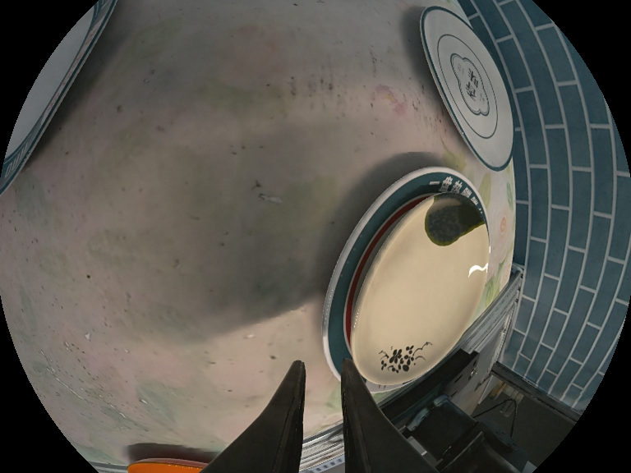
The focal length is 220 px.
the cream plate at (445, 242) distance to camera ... 15 cm
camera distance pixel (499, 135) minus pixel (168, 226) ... 8 cm
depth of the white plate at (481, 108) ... 16 cm
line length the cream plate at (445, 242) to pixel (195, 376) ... 20 cm
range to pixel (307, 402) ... 14 cm
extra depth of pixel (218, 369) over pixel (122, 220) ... 3 cm
